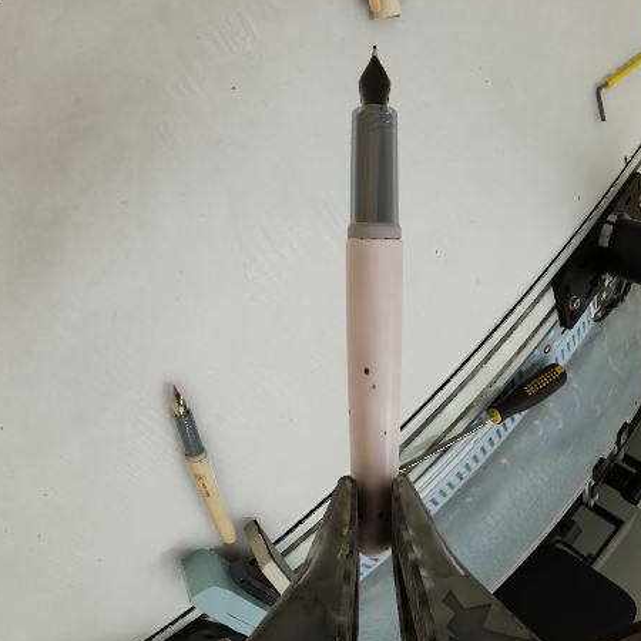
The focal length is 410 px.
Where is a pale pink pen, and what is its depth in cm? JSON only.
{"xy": [363, 363], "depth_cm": 8.2}
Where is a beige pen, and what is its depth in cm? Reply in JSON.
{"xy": [218, 517], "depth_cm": 19.9}
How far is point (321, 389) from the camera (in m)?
0.23
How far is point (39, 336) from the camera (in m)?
0.13
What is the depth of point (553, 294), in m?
0.35
